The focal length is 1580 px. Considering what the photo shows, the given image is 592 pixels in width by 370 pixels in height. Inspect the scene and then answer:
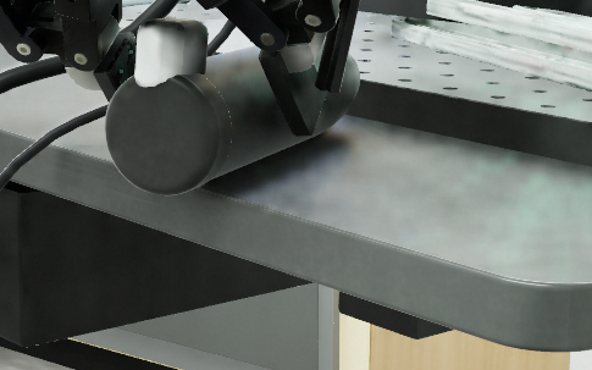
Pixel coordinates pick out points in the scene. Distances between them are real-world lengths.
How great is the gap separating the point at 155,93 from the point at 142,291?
42.7 centimetres

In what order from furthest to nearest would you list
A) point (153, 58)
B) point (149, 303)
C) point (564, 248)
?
point (149, 303), point (153, 58), point (564, 248)

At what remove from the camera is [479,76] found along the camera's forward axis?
66.9cm

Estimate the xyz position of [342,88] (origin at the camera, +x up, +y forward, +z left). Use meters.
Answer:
(0.036, 0.592, -0.017)

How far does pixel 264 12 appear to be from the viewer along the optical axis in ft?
1.618

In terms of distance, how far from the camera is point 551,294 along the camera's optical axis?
1.375 ft

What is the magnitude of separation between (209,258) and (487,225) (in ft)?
1.557

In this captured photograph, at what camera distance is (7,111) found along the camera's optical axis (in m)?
0.652

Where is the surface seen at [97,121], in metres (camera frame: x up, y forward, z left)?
(0.025, 0.635, 0.080)

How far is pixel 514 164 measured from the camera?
571 mm

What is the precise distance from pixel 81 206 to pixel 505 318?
1.579ft

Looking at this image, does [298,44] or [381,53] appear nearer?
[298,44]

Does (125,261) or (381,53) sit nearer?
(381,53)

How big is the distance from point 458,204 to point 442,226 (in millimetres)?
31

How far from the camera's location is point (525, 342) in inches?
16.68

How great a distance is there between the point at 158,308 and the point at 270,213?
43.7cm

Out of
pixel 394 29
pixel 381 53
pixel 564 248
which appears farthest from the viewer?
pixel 394 29

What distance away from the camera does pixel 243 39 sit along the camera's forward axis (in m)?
0.768

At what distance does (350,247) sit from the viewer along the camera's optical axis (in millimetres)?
468

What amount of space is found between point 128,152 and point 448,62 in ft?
0.791

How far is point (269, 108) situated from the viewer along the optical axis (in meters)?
0.531

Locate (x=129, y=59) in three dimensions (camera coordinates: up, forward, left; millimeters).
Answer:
(43, 544, 57)

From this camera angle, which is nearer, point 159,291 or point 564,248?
point 564,248
